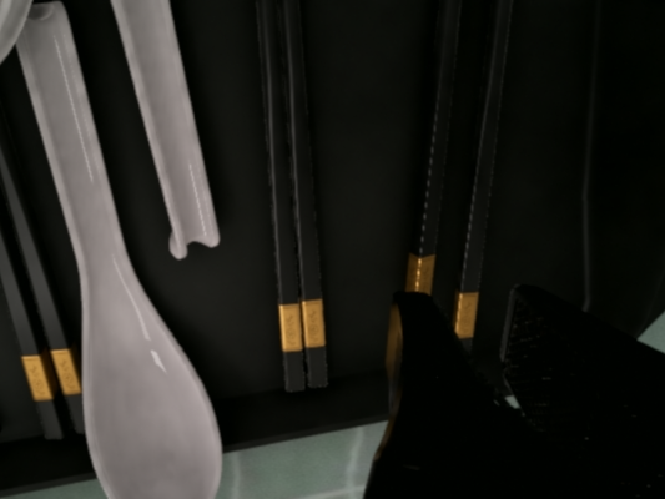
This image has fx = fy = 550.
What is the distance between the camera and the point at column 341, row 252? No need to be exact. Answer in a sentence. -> The camera is 7 inches from the point at column 341, row 252.
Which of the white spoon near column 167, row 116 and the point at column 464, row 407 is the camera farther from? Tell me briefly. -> The white spoon near column 167, row 116, by depth.
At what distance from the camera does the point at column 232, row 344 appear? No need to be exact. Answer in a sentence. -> Its depth is about 7 inches.
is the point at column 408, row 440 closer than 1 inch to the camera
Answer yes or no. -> no
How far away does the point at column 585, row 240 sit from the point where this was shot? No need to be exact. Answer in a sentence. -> The depth is 7 inches.
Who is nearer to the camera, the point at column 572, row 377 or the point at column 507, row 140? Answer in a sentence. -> The point at column 572, row 377 is the nearer one.
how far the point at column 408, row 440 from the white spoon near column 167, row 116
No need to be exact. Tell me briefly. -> Close to 4 inches.
